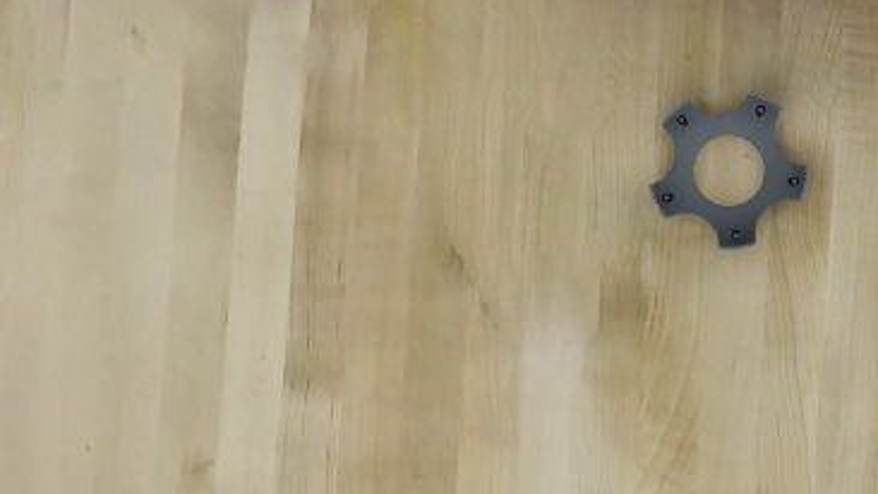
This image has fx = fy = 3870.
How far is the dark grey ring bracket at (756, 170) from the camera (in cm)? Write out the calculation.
Physical size ≈ 9.9 cm
Edge pixels: (671, 170), (808, 170)
Size in the image = 808 - 671 = 137 px
Depth = focal length · physical size / size in the image = 3870 · 9.9 / 137 = 279.7 cm
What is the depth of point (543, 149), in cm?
277.1
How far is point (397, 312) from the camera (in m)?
2.76
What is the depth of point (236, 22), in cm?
278.1
